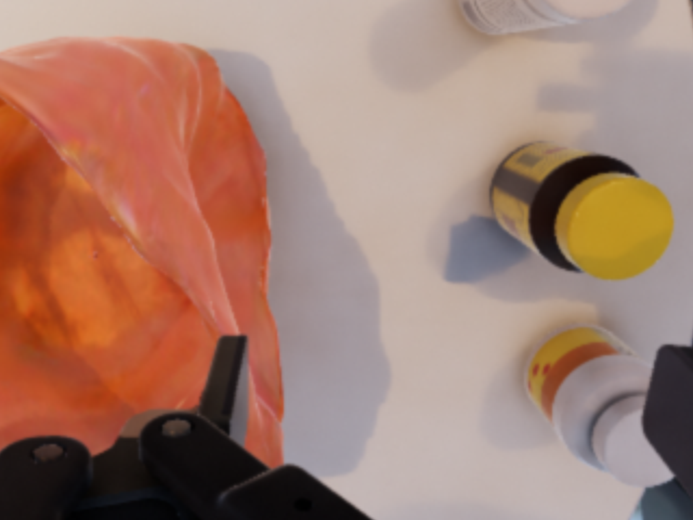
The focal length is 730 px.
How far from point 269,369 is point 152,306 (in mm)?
129

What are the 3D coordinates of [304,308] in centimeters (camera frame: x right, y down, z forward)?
(-2.4, 2.8, 40.7)

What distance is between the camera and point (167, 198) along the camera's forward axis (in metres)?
0.25

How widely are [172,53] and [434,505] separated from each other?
12.04 inches

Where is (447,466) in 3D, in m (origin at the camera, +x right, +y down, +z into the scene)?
(0.060, 0.124, 0.439)

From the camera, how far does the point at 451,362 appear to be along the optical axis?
422mm

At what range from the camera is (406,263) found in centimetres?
40.5

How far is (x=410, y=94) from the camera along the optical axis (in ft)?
1.26

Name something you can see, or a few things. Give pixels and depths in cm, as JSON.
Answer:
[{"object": "short wide supplement bottle", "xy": [557, 384], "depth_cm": 37.7}]

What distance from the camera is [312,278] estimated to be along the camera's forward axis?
403 mm

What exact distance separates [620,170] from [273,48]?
0.570 ft

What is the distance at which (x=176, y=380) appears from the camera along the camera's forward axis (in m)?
0.41

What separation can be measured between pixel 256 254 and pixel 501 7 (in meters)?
0.14

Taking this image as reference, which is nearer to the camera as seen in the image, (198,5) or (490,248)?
(198,5)

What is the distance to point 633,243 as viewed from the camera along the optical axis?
0.993ft

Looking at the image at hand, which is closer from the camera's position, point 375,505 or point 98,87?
point 98,87

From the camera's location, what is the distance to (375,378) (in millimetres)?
421

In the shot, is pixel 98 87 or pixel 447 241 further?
pixel 447 241
